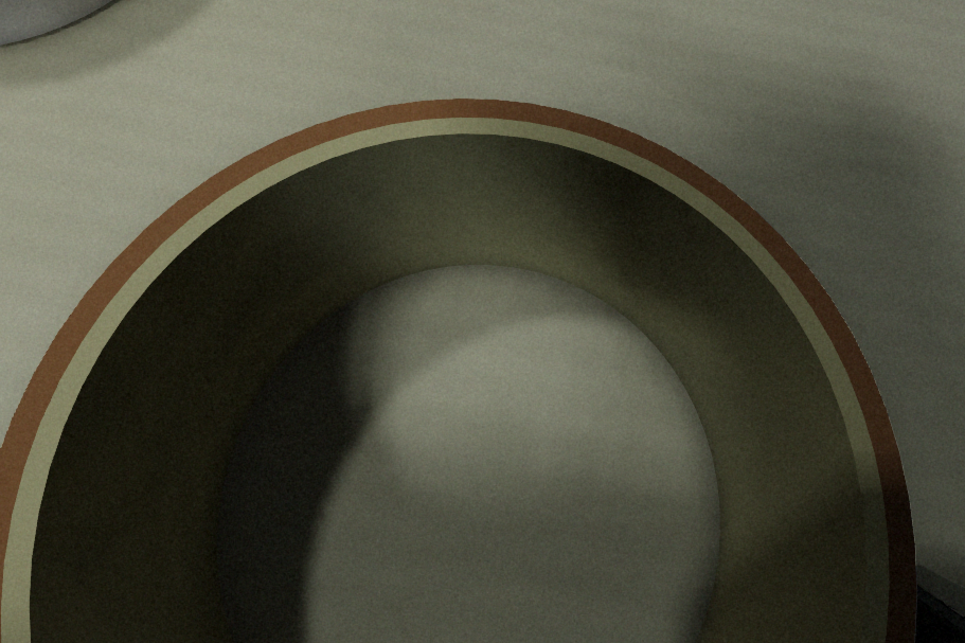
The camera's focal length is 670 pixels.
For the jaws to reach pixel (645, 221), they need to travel 2.1 cm to the right, 4.7 cm up and 1.0 cm forward.
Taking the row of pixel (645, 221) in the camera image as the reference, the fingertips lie below it.
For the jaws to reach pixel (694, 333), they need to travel 3.0 cm to the right, 2.8 cm up and 1.6 cm forward.
